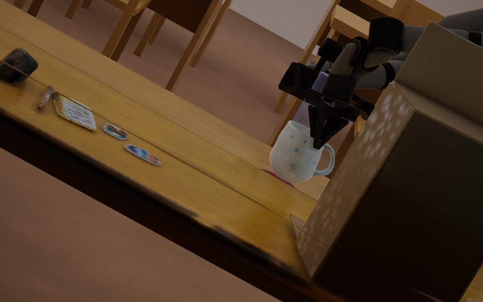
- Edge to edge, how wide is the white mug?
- 0.13 m
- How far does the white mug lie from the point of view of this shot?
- Looks like 2.66 m.
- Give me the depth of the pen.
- 2.22 m, roughly.
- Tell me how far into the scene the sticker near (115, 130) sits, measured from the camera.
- Approximately 2.28 m.
